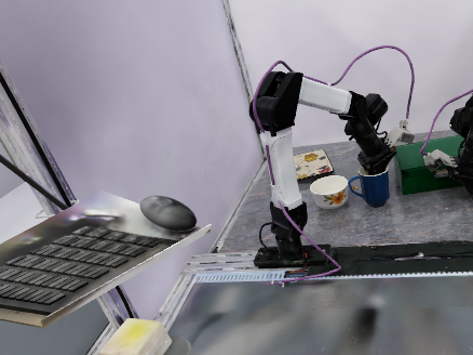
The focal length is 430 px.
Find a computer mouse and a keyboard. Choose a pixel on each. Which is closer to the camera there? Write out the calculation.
Computer mouse: at (153, 207), depth ≈ 69.8 cm
Keyboard: at (44, 290), depth ≈ 56.2 cm
Compare the depths: 56.2 < 69.8
Answer: keyboard
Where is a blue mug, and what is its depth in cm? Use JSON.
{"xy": [380, 192], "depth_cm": 122.7}
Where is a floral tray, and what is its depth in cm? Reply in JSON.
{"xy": [315, 163], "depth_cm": 159.7}
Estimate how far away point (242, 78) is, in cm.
166.4
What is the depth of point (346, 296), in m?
0.976
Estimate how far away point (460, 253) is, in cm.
101.7
